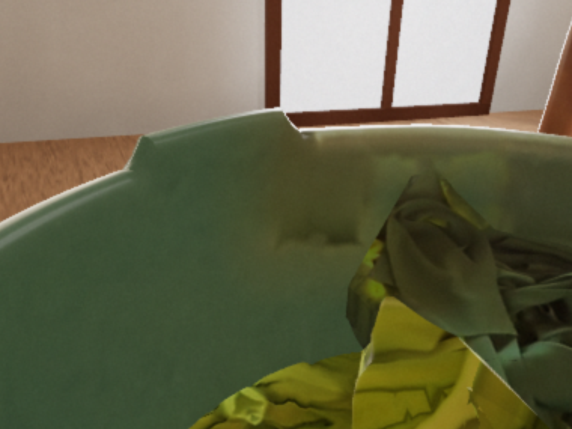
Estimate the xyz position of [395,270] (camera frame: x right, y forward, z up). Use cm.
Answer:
(7.2, 40.5, -3.7)

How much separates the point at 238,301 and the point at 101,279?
10.5cm

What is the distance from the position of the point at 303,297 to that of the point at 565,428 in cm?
20.1

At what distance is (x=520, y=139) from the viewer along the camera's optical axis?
44.2 cm

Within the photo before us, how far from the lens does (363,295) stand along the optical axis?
1.305 ft

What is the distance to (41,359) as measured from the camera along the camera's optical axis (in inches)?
12.34

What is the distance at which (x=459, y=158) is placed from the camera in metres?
0.450

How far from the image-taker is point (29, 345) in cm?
30.7

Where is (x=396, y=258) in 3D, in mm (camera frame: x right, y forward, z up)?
(74, 413, -30)

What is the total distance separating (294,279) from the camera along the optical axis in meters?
0.450

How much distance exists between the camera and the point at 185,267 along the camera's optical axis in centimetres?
39.9

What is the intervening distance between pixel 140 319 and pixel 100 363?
3.6 cm

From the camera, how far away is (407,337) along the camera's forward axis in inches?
9.15

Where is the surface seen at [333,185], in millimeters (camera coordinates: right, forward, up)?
(34, 445, 19)

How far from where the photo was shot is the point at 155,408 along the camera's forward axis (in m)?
0.383
